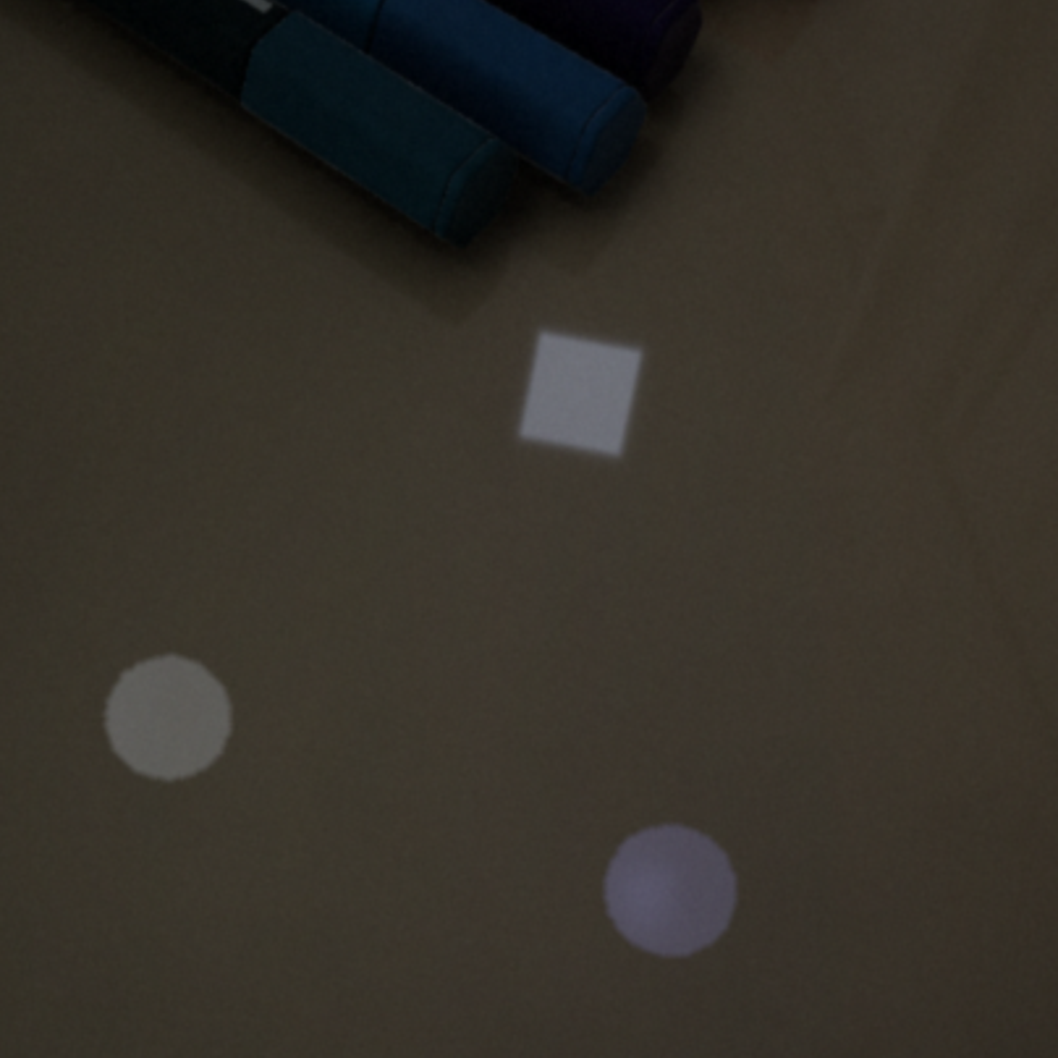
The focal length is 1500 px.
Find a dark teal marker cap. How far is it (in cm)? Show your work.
Position in the image: (373, 134)
Edge pixels: (254, 45), (500, 209)
Span in the image = √((500 − 254)² + (209 − 45)²) = 296 px
Actual span ≈ 2.8 cm
Distance = focal length × actual span / span in the image = 1500 × 2.8 / 296 = 14.2 cm
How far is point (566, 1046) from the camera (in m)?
0.12
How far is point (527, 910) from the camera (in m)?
0.12
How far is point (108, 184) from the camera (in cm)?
15.1
